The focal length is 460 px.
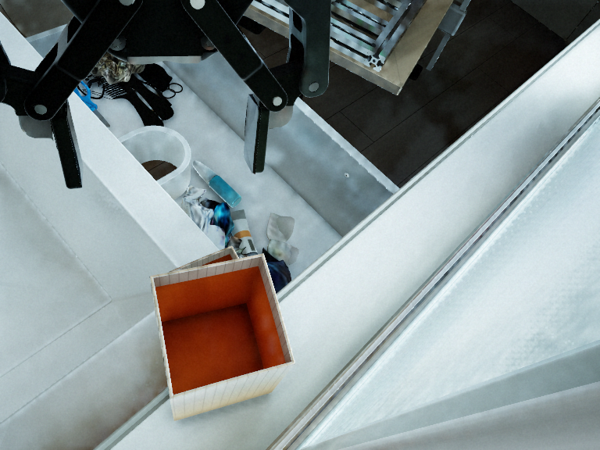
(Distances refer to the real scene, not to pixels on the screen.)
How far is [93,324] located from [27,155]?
0.249 meters

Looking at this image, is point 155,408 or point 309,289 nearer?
point 155,408

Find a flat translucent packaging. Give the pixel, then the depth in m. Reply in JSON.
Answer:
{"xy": [282, 226], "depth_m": 0.858}

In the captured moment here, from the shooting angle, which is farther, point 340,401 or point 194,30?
point 340,401

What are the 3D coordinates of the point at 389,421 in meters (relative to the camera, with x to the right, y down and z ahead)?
(0.026, 0.058, 0.137)

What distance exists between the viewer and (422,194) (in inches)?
17.95

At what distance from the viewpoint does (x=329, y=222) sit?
34.62 inches

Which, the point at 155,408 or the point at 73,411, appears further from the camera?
the point at 73,411

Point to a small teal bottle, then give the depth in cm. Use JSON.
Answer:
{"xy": [214, 183], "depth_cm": 84.5}

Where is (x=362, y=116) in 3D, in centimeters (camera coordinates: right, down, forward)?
(25.7, -44.7, 191.5)

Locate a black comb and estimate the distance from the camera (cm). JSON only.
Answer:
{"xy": [130, 94], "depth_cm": 93.0}

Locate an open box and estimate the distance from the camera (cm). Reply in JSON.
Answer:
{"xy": [243, 347], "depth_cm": 34.5}

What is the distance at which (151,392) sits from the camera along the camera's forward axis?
0.438 m

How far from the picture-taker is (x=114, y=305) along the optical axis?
0.574 meters

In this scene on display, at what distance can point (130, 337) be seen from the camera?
1.501 feet

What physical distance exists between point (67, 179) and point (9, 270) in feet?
1.531

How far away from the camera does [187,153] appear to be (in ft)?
2.656

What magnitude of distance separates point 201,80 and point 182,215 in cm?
48.2

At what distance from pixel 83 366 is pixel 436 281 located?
1.097 feet

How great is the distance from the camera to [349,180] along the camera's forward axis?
0.766 meters

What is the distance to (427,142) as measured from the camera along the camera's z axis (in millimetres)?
1920
